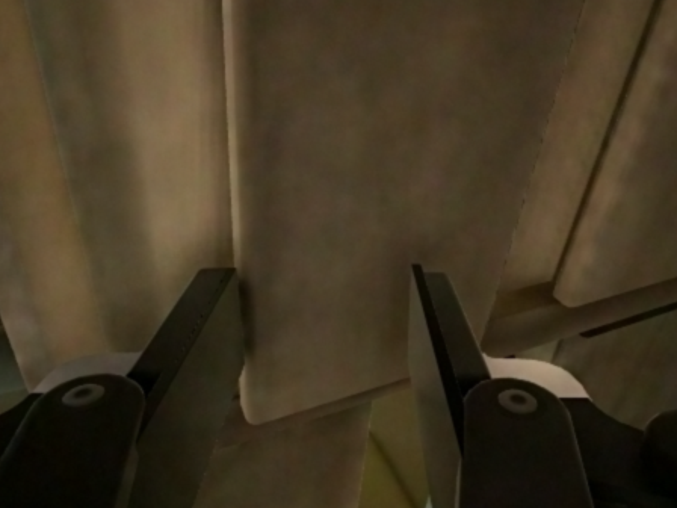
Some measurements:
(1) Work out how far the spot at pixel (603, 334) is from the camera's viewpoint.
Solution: 20 centimetres from the camera.
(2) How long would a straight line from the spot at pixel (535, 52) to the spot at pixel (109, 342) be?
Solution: The distance is about 10 centimetres.
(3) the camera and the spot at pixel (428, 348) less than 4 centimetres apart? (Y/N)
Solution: N
